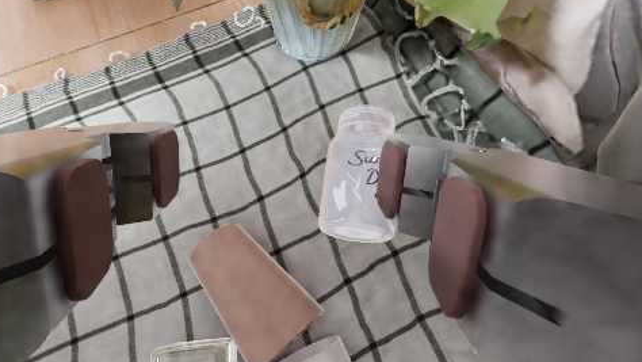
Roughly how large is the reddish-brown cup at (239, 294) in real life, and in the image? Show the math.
True span ≈ 11.2 cm
Endpoints: (193, 248), (289, 344)
Span in the image = √((289 − 193)² + (344 − 248)²) = 136 px
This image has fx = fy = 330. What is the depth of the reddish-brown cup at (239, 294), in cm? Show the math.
Depth = focal length × true span ÷ span in the image = 330 × 11.2 ÷ 136 = 27.2 cm
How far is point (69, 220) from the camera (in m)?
0.06
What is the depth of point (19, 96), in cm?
41.7
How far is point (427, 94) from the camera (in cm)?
37.9
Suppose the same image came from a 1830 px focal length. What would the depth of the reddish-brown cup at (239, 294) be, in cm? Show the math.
Depth = focal length × true span ÷ span in the image = 1830 × 11.2 ÷ 136 = 150.7 cm
